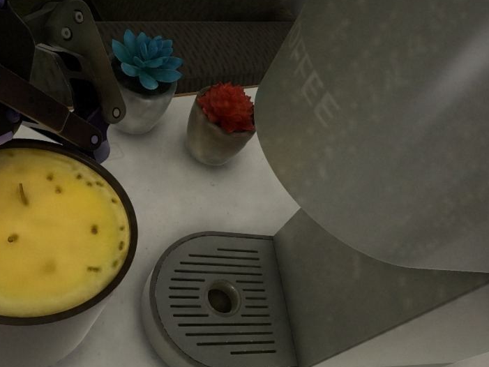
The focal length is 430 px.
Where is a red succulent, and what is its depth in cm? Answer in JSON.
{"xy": [222, 118], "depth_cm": 36.6}
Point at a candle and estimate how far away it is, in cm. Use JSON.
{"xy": [66, 220], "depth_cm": 19.6}
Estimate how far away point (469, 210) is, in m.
0.12
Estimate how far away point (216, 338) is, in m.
0.29
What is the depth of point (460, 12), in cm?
9.1
